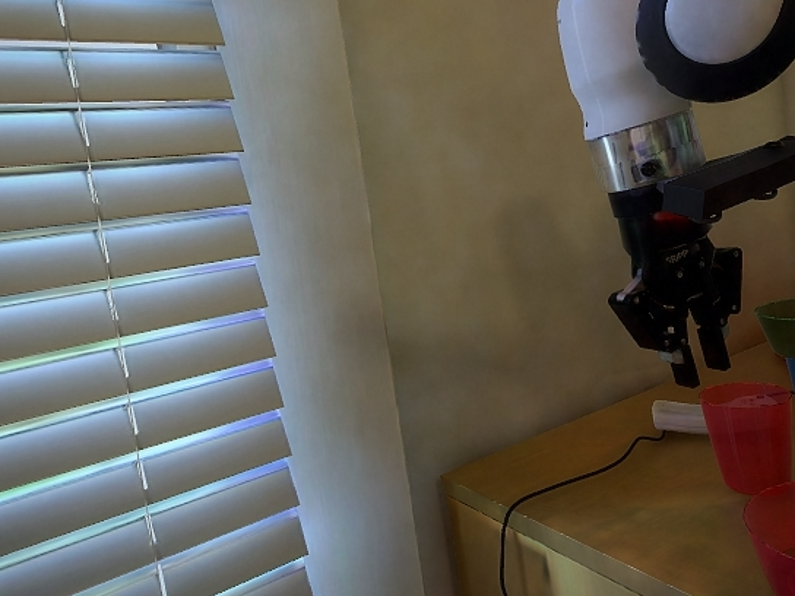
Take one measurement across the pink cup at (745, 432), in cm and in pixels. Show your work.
Actual size ≈ 10.4 cm
Opposite edges: (745, 382), (745, 493)
Apparent size = 493 - 382 = 111 px
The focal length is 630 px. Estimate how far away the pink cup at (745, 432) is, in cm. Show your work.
Depth = focal length * actual size / apparent size = 630 * 10.4 / 111 = 59.0 cm
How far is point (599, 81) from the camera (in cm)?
49.3
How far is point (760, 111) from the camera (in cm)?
112.5
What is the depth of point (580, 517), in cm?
55.9
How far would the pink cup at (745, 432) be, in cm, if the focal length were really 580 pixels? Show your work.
Depth = focal length * actual size / apparent size = 580 * 10.4 / 111 = 54.3 cm
